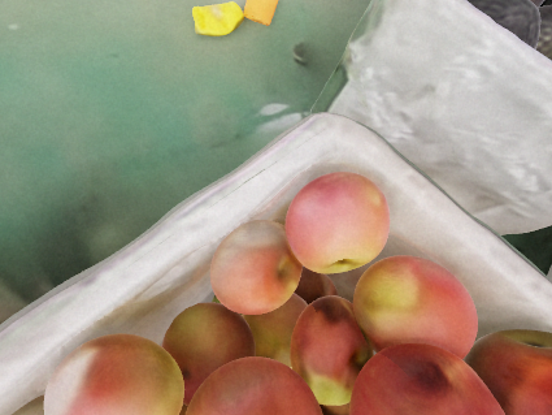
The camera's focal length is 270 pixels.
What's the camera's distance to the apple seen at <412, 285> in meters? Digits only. 0.175
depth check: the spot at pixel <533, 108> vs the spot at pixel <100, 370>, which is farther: spot at pixel <533, 108>
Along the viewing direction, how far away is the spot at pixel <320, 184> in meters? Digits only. 0.183
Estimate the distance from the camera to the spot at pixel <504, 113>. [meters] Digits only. 0.316
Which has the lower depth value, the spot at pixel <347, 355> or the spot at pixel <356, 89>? spot at pixel <347, 355>
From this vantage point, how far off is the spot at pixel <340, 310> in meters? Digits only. 0.194
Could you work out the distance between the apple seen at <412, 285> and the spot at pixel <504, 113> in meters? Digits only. 0.253
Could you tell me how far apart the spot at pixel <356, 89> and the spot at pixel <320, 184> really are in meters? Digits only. 0.306
